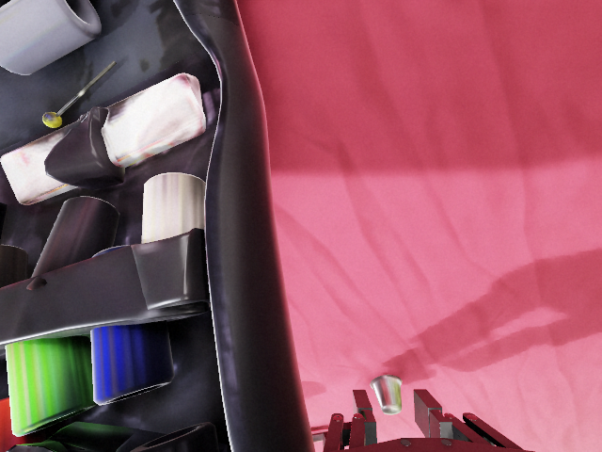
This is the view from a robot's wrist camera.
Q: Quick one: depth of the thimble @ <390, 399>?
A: about 17 centimeters
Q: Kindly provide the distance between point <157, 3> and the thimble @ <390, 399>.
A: about 20 centimeters
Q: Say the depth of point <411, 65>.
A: about 9 centimeters
